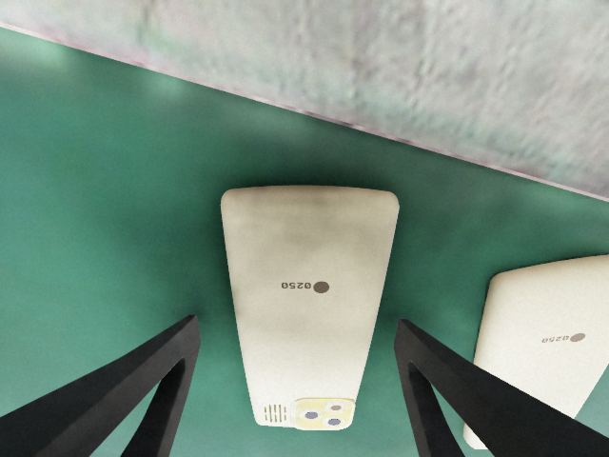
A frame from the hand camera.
to point at the surface at column 138, row 304 how must the gripper move in left right and up down
Report lengths in inches. Tell me briefly.
=> It needs 2.5in to the left and 0.2in up.
to point at the surface at column 354, row 434 how must the gripper move in left right and up down
Report lengths in inches. Tell me briefly.
=> It needs 1.3in to the right and 4.2in down.
to point at the surface at column 193, row 445 how must the gripper move in left right and up down
Report lengths in inches. Tell me briefly.
=> It needs 2.6in to the left and 4.6in down.
Approach-axis distance from fingertips to the surface at column 193, row 445, please. Report lengths in inches. Tell me briefly.
=> 1.1in forward.
